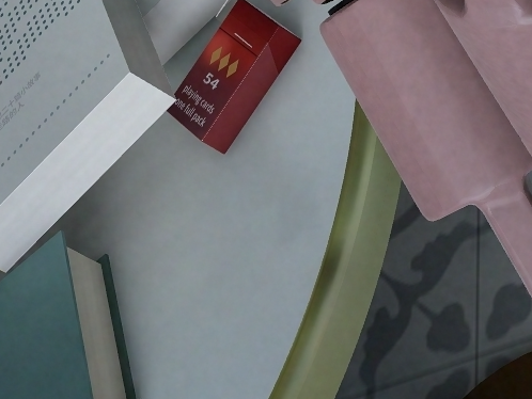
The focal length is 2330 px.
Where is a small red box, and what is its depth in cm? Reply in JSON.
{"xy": [239, 46], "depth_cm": 147.5}
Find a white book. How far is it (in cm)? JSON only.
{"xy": [28, 118], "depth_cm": 149.7}
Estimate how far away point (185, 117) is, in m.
1.482
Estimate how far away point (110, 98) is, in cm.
144.9
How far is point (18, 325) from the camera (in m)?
1.473
